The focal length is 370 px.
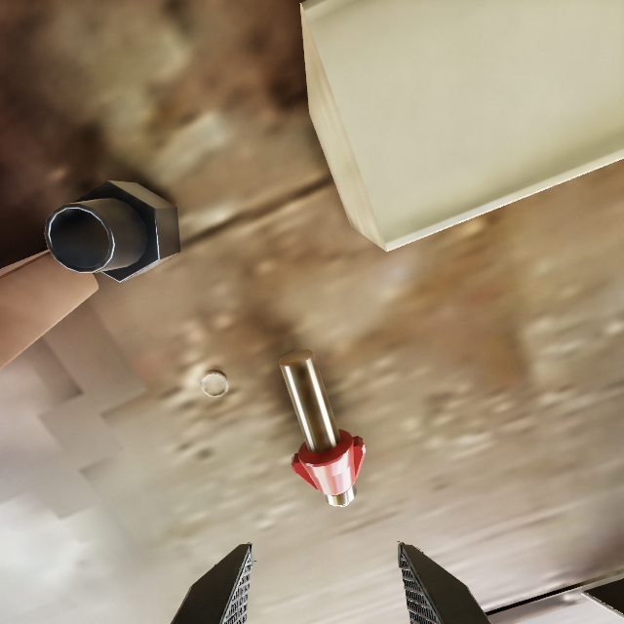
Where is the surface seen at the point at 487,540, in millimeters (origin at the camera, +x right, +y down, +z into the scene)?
(67, 87, 140)

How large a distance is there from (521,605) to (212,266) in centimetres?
17.8

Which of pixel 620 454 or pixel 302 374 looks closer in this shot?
pixel 302 374

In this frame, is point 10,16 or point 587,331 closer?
point 10,16

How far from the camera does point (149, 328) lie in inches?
4.58

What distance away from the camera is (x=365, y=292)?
11.2 centimetres

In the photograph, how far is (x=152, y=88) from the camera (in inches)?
3.81

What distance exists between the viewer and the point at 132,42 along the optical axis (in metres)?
0.094

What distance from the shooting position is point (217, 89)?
0.317 feet

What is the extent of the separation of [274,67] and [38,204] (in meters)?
0.077

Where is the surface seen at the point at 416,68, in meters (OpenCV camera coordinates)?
(0.013, -0.029, 0.044)

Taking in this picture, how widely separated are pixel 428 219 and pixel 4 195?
11.9 cm

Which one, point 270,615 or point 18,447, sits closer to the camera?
point 18,447

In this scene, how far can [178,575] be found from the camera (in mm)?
147

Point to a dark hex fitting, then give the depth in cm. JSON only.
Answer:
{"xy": [135, 237], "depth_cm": 8.6}

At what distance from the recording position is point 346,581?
14.7 centimetres

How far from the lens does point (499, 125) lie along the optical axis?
0.150 ft

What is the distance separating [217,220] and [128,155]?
0.029 metres
